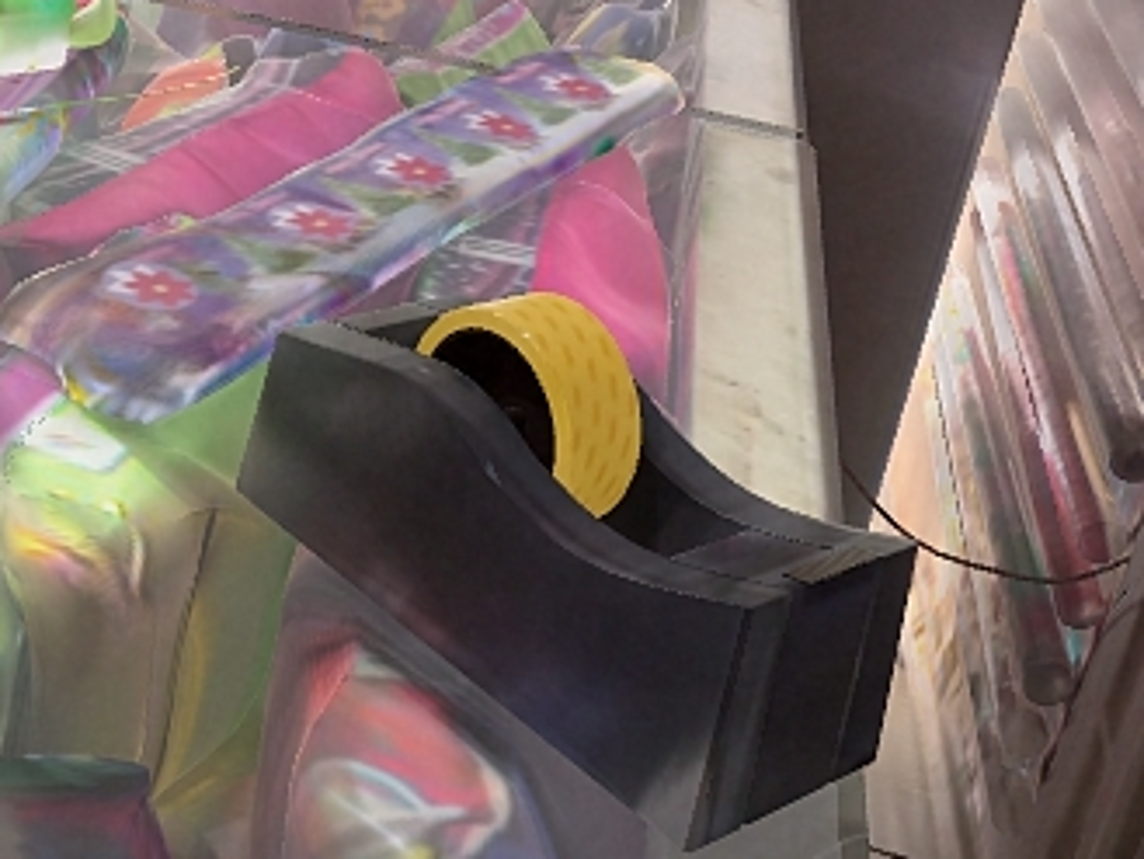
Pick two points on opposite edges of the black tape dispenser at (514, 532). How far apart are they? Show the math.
Real size ≈ 15.0 cm
Endpoints: (261, 389), (879, 740)
Apparent size = √((879 - 261)² + (740 - 389)²) = 711 px
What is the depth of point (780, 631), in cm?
38.2
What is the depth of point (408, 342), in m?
0.468
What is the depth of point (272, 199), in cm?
59.3
